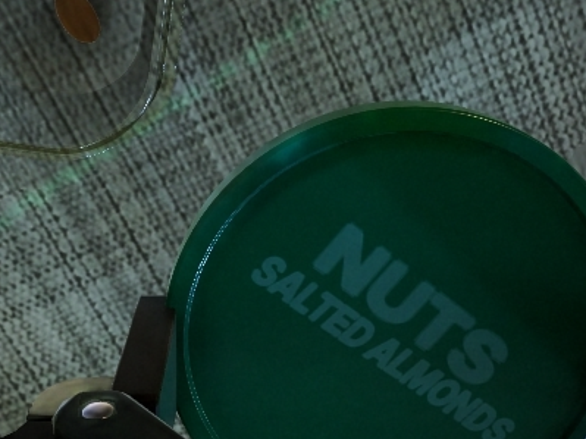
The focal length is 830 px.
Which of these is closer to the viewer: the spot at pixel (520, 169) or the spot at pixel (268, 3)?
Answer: the spot at pixel (520, 169)
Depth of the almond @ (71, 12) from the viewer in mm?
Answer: Looks like 208 mm.
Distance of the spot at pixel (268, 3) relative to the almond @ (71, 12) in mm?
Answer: About 51 mm.
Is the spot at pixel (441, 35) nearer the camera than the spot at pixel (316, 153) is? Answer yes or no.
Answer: no
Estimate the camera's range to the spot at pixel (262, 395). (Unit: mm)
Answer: 155 mm from the camera.
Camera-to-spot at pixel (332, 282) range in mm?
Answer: Roughly 149 mm from the viewpoint.
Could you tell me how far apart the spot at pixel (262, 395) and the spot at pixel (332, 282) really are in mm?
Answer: roughly 26 mm
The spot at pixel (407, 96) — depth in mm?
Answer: Estimated at 230 mm.
